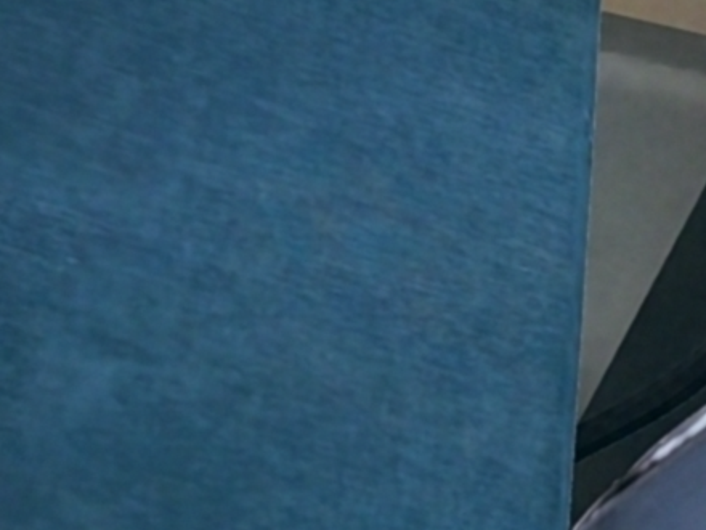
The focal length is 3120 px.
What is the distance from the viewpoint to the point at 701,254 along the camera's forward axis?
52.91 inches

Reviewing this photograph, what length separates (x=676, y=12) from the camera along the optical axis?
237.3 centimetres

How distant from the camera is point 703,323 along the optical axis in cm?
130.9

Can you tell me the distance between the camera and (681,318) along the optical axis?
4.417ft
